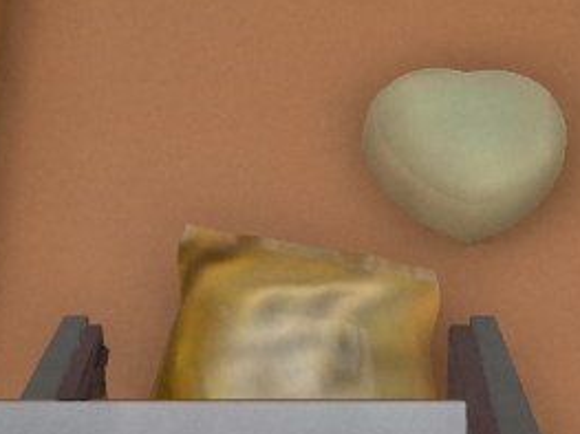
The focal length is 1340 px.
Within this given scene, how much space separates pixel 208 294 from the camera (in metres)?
0.185

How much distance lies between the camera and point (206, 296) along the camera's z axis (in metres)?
0.185

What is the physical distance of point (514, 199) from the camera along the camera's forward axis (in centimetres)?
21.6

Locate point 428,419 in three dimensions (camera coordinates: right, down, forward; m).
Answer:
(0.007, 0.010, 0.070)

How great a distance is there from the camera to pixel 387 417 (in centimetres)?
7.0

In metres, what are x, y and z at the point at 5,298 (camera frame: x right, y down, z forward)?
(-0.046, 0.013, 0.220)

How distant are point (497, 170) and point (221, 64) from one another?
5.6 cm

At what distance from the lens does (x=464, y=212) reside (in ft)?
0.705

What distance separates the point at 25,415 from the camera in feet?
0.230

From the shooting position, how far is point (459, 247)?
22.2 cm

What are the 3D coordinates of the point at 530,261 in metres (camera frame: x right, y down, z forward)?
(0.040, 0.007, 0.221)

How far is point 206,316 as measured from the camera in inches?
7.23

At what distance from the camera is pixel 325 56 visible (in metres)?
0.239
